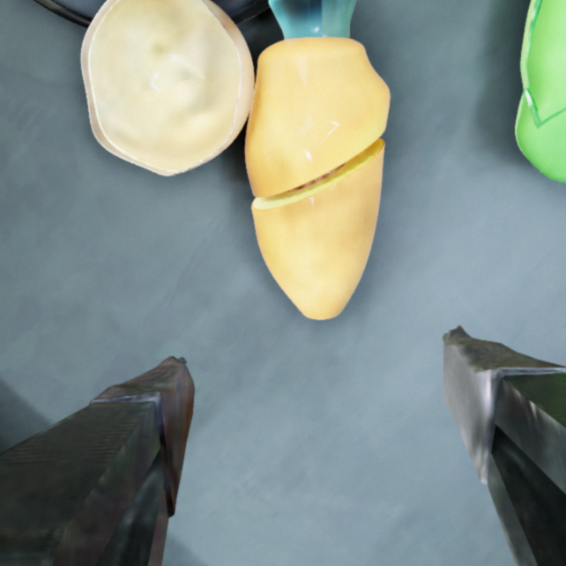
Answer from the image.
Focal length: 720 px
Going by depth from the camera, is the orange toy carrot located at x=299, y=107 the nearer one relative to the spot at x=243, y=160? -> Yes.
Which lies at a shorter distance from the camera: the spot at x=416, y=448 or the spot at x=472, y=441? -> spot at x=472, y=441
Quick one: the spot at x=295, y=346 or the spot at x=556, y=445, which is farther out from the camera? -> spot at x=295, y=346
Tell which is farther away: the spot at x=118, y=124 or the spot at x=282, y=459. -> spot at x=282, y=459
